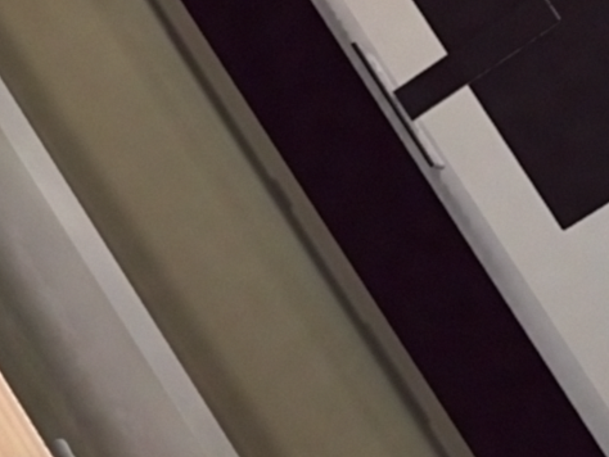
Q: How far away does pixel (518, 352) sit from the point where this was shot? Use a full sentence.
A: The range from the camera to pixel (518, 352) is 1.50m.
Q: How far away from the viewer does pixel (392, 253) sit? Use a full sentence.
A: Looking through the camera, pixel (392, 253) is about 1.53m away.
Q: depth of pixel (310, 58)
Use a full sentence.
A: Seen from the camera, pixel (310, 58) lies at a depth of 1.54m.
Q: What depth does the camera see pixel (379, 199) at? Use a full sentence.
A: Relative to the camera, pixel (379, 199) sits at a depth of 1.53m.
